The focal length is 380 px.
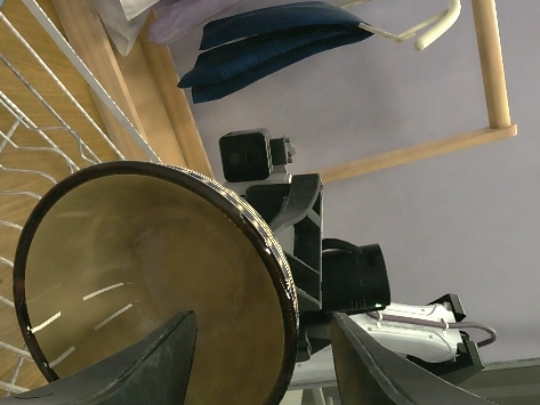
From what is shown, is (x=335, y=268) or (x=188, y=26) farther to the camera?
(x=188, y=26)

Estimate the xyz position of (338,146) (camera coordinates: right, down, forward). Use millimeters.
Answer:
(139, -113, 790)

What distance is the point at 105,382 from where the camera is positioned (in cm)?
7.6

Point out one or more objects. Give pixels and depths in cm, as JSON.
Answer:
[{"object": "dark blue cloth", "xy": [297, 24], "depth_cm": 54.2}, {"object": "cream hanger", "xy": [454, 5], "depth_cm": 42.8}]

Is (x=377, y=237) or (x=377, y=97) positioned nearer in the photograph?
(x=377, y=97)

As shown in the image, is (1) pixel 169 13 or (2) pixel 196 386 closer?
(2) pixel 196 386

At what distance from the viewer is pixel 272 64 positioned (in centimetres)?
56.7

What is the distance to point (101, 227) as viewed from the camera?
165 mm

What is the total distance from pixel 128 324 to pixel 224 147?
0.598 ft

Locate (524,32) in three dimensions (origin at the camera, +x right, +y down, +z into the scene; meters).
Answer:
(0.439, -0.293, 0.691)

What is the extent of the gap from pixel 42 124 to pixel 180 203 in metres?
0.385

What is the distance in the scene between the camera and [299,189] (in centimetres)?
27.4

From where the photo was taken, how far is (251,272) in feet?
0.563

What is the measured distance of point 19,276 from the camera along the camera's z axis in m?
0.141

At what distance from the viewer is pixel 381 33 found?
1.487 ft

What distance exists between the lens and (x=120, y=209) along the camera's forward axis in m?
0.164

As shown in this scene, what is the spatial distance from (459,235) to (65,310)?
0.782 metres

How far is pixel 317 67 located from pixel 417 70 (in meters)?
0.184
